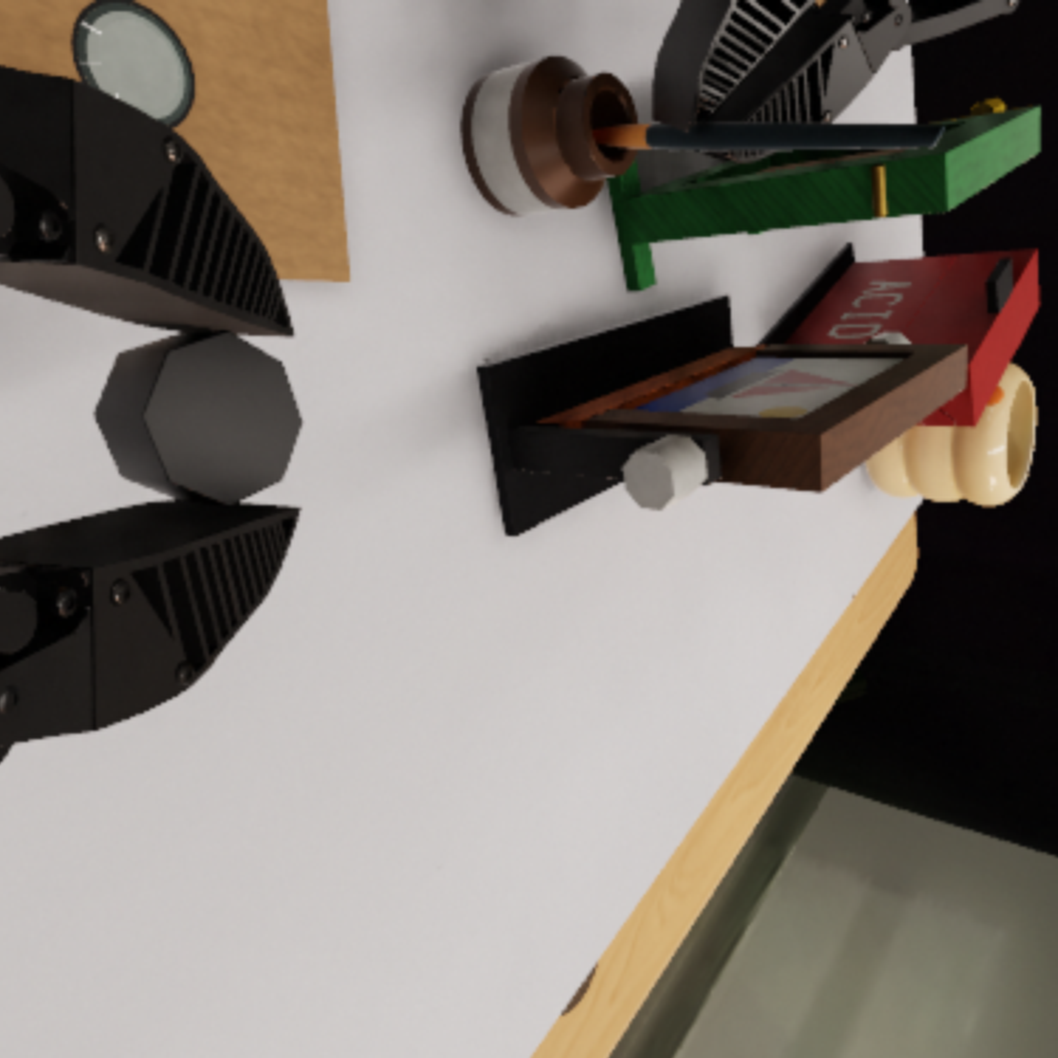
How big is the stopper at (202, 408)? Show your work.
Real span: about 3.2 cm
Opposite edges: (168, 495), (233, 333)
Span in the image = sqrt((233 - 168)^2 + (495 - 333)^2) = 175 px
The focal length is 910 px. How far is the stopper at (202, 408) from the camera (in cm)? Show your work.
Distance = focal length * real span / span in the image = 910 * 3.2 / 175 = 16.6 cm
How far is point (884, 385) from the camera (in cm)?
34.9
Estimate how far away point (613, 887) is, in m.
0.473
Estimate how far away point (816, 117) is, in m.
0.302
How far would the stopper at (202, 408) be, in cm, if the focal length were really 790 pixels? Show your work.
Distance = focal length * real span / span in the image = 790 * 3.2 / 175 = 14.4 cm
